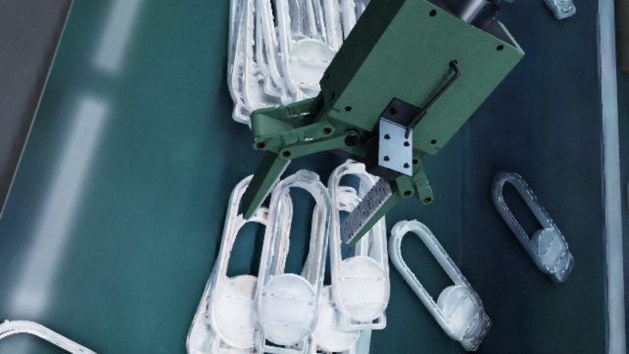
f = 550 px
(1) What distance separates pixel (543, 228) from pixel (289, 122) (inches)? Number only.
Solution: 20.2
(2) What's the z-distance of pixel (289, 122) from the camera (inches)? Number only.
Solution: 15.7
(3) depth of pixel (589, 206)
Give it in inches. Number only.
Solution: 32.7
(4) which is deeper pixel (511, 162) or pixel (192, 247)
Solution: pixel (511, 162)
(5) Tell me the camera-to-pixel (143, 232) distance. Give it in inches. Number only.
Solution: 19.3
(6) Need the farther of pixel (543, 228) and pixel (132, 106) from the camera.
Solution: pixel (543, 228)
